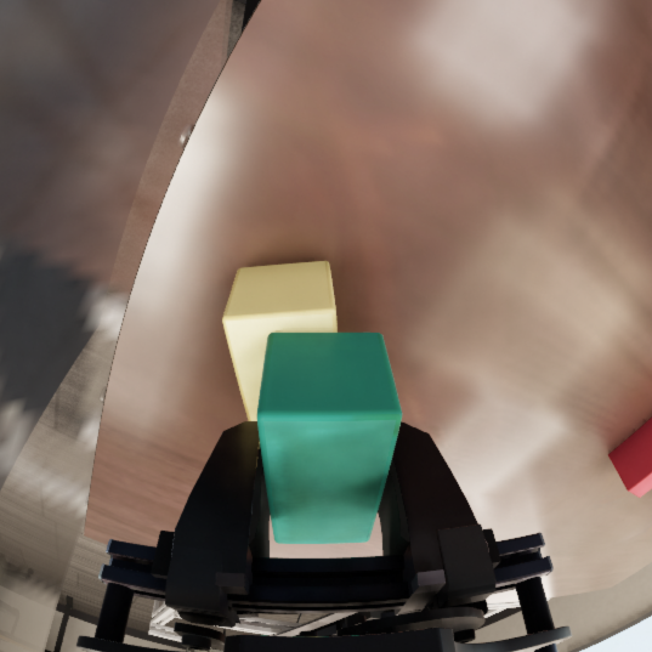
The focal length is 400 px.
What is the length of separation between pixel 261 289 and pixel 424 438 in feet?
0.191

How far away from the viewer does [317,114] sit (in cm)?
9.5

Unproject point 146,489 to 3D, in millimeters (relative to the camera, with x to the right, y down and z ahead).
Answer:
(-97, 90, 192)

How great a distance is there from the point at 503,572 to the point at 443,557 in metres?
0.018

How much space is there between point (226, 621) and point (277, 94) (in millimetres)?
125

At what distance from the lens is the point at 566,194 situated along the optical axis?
0.358 ft

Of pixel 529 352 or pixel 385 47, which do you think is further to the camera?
pixel 529 352

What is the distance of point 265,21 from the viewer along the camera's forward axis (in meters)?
0.080

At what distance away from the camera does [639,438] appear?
182 mm

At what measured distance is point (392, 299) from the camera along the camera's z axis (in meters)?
0.129

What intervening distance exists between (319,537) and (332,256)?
84mm

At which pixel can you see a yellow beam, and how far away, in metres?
(248, 316), 0.097 metres

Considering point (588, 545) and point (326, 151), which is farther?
point (588, 545)

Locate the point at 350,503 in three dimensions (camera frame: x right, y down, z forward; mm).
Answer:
(6, 45, 96)

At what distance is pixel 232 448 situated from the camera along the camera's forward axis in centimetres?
9.2

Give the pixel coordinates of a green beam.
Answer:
[321,441]

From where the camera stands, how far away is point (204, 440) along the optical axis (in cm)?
16.6

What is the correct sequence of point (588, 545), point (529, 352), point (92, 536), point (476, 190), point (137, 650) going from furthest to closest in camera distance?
point (588, 545) → point (92, 536) → point (529, 352) → point (476, 190) → point (137, 650)

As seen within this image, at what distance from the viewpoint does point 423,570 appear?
66mm
